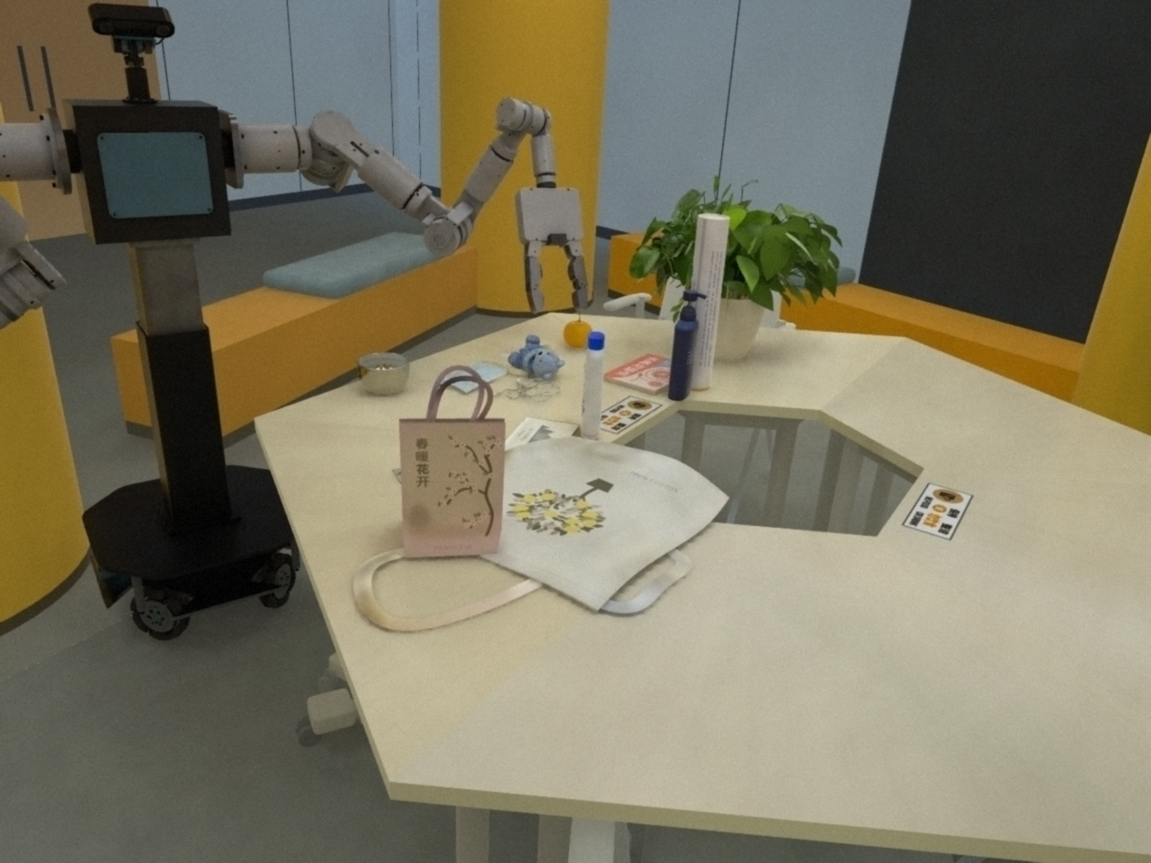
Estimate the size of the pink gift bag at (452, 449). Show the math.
Physical size ≈ 28.0 cm
Edges: (449, 366), (456, 555)
Size in pixels = √((456 − 449)² + (555 − 366)²) = 189 px
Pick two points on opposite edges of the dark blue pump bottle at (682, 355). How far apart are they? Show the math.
Physical size ≈ 17.6 cm
Edges: (677, 400), (687, 321)
Size in pixels = √((687 − 677)² + (400 − 321)²) = 80 px
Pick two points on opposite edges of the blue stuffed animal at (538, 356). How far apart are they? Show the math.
Physical size ≈ 11.6 cm
Edges: (512, 374), (553, 347)
Size in pixels = √((553 − 512)² + (374 − 347)²) = 49 px
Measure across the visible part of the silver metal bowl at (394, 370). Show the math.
Physical size ≈ 10.8 cm
Edges: (357, 373), (409, 373)
Size in pixels = 409 − 357 = 52 px
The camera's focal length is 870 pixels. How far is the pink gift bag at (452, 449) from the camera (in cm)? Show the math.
Distance from the camera = focal length × physical size ÷ size in pixels = 870 × 28.0 ÷ 189 = 128.9 cm
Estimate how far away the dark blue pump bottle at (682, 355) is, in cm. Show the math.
Distance from the camera = focal length × physical size ÷ size in pixels = 870 × 17.6 ÷ 80 = 191.4 cm
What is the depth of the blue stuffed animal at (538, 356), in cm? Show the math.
Distance from the camera = focal length × physical size ÷ size in pixels = 870 × 11.6 ÷ 49 = 206.0 cm
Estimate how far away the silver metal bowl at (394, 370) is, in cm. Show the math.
Distance from the camera = focal length × physical size ÷ size in pixels = 870 × 10.8 ÷ 52 = 180.7 cm
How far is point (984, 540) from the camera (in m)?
1.43
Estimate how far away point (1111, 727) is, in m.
1.03
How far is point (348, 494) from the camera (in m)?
1.45
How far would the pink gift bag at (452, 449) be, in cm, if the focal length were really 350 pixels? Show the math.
Distance from the camera = focal length × physical size ÷ size in pixels = 350 × 28.0 ÷ 189 = 51.9 cm
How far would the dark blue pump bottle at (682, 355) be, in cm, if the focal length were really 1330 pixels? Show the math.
Distance from the camera = focal length × physical size ÷ size in pixels = 1330 × 17.6 ÷ 80 = 292.6 cm
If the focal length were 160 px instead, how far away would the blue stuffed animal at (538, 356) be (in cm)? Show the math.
Distance from the camera = focal length × physical size ÷ size in pixels = 160 × 11.6 ÷ 49 = 37.9 cm
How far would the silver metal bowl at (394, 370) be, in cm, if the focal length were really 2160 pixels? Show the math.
Distance from the camera = focal length × physical size ÷ size in pixels = 2160 × 10.8 ÷ 52 = 448.6 cm
